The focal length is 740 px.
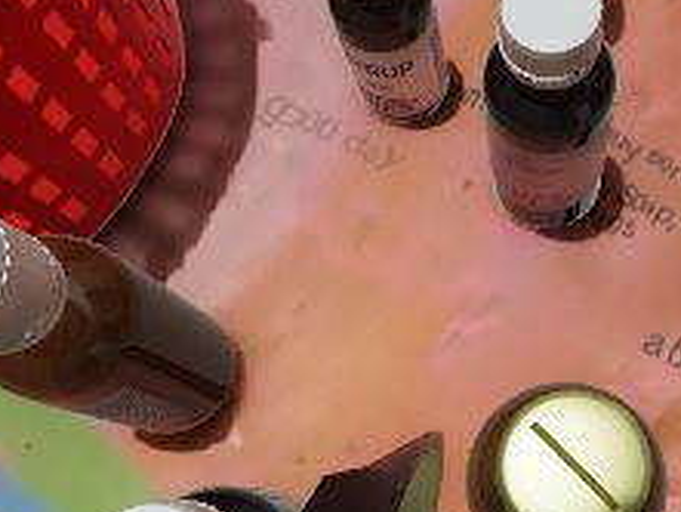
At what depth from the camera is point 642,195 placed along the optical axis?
280 millimetres

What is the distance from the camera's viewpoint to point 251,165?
0.326m

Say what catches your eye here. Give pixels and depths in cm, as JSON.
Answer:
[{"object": "amber bottle white cap", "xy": [115, 368], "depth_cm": 22.8}]

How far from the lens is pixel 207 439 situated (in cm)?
28.9

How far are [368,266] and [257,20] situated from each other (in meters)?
0.121

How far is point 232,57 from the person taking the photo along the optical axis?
0.346 metres

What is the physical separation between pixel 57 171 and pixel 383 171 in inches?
4.45

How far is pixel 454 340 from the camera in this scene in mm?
278

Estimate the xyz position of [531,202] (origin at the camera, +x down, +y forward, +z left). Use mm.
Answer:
(-19, 263, -68)

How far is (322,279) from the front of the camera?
0.301 meters

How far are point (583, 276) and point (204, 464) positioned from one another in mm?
159

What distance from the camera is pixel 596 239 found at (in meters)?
0.279

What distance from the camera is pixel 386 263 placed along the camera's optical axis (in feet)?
0.973

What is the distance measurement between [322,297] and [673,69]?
169mm

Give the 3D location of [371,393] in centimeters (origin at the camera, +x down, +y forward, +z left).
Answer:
(5.2, 27.9, -1.2)
